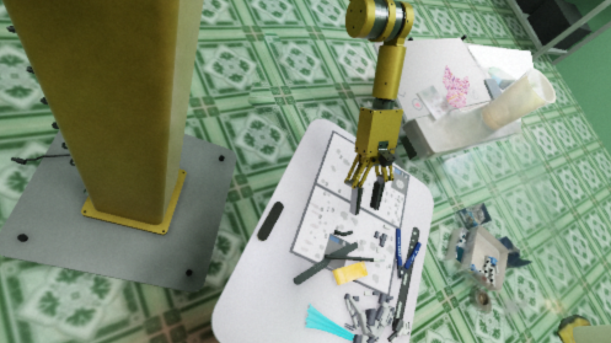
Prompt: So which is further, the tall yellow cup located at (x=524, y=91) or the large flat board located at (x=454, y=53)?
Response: The large flat board, it's more distant.

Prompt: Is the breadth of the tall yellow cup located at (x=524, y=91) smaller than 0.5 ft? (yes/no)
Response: yes

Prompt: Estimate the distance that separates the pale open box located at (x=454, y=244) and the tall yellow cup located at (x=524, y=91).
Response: Best guess: 1.9 ft.

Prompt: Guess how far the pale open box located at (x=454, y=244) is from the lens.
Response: Somewhere near 4.0 ft.

